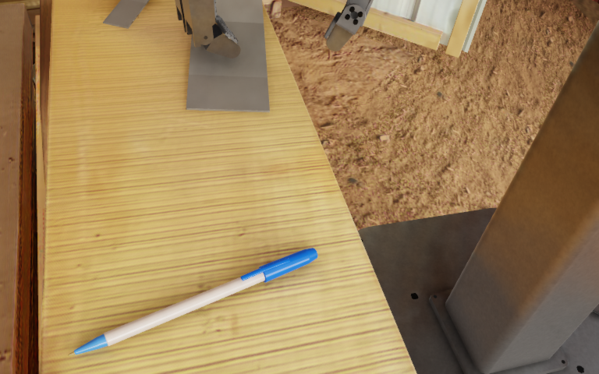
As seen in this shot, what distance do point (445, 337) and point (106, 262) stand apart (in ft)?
2.495

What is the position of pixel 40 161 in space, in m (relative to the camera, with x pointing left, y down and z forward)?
(0.339, -0.033, 0.779)

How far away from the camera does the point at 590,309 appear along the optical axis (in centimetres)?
85.3

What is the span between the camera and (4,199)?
2.905 feet

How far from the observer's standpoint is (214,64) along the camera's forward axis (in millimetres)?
487

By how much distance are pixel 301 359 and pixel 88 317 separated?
0.385ft

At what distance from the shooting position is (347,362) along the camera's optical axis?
32.1 cm

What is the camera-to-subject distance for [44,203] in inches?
28.88

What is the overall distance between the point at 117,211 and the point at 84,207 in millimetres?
20

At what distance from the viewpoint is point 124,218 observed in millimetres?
371

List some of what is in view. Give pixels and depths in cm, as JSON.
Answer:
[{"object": "pen", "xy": [103, 340], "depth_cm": 30.8}, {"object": "narrow grey strip", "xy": [133, 8], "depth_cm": 52.9}]

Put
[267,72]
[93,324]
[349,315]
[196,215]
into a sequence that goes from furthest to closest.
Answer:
[267,72] → [196,215] → [349,315] → [93,324]

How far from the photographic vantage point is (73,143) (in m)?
0.410

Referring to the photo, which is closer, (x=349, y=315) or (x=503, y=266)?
(x=349, y=315)

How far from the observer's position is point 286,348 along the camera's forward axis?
0.323 meters

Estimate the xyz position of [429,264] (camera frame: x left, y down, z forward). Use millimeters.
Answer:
(-237, 142, 1087)

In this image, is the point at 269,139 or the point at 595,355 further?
the point at 595,355

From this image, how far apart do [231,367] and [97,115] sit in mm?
219
